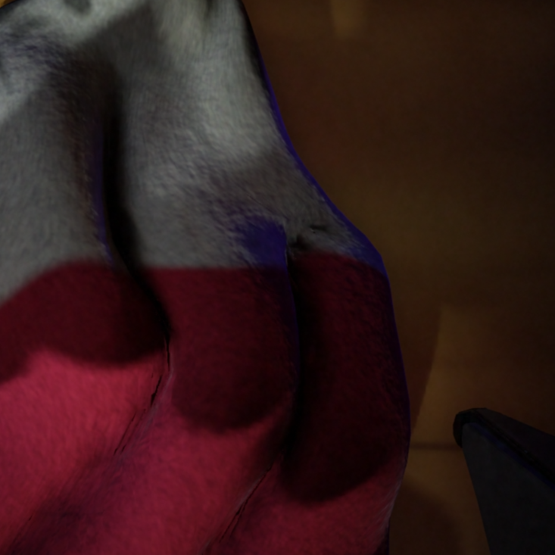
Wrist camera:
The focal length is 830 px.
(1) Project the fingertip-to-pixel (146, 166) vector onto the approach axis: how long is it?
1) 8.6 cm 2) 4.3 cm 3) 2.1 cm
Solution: 3) 2.1 cm
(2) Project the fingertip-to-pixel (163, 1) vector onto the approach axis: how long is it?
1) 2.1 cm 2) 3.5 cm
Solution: 2) 3.5 cm
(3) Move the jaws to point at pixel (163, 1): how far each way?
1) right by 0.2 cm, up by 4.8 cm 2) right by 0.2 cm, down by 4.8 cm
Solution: 1) right by 0.2 cm, up by 4.8 cm
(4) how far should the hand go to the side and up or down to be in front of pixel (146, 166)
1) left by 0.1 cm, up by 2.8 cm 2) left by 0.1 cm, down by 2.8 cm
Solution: 1) left by 0.1 cm, up by 2.8 cm
